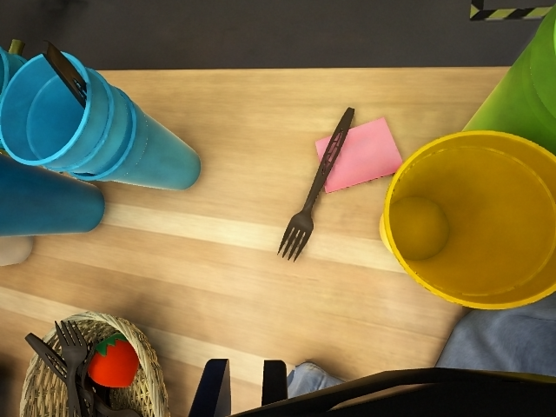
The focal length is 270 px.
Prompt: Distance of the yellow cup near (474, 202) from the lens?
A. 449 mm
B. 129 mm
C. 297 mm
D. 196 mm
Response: D.

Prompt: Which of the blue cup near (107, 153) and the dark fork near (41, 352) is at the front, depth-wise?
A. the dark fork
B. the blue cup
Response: B.

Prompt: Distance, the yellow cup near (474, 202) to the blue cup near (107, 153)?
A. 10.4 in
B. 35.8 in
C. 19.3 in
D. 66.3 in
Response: A.

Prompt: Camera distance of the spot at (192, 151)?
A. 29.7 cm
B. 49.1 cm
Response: A.

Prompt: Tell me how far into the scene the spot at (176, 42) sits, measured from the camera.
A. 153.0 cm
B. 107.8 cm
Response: A.

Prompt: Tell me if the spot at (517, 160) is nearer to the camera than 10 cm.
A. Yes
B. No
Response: B.

